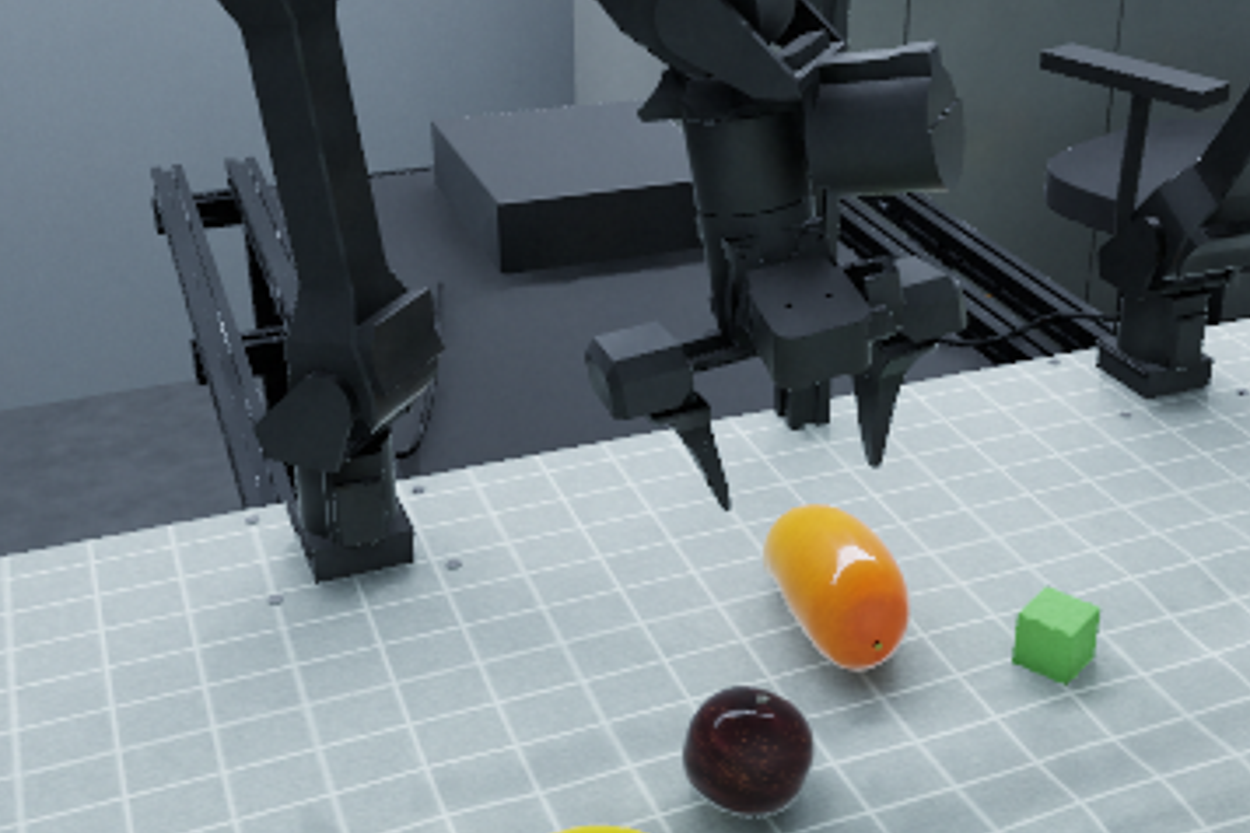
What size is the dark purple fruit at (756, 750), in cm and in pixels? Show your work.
Real size ≈ 6.2 cm
Edges: (682, 750), (814, 750)
Apparent size = 814 - 682 = 132 px
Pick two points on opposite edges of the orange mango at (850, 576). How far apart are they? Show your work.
Real size ≈ 6.4 cm
Edges: (791, 613), (890, 553)
Apparent size = sqrt((890 - 791)^2 + (613 - 553)^2) = 116 px
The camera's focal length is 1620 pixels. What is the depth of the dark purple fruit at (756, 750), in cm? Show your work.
Depth = focal length * real size / apparent size = 1620 * 6.2 / 132 = 76.1 cm
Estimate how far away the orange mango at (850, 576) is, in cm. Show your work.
Depth = focal length * real size / apparent size = 1620 * 6.4 / 116 = 89.4 cm
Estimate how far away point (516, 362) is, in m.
1.305
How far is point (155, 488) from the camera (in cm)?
250.6
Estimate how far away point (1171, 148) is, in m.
2.587
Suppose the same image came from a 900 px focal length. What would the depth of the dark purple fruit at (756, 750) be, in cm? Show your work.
Depth = focal length * real size / apparent size = 900 * 6.2 / 132 = 42.3 cm
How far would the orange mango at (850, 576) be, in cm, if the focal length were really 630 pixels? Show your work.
Depth = focal length * real size / apparent size = 630 * 6.4 / 116 = 34.8 cm
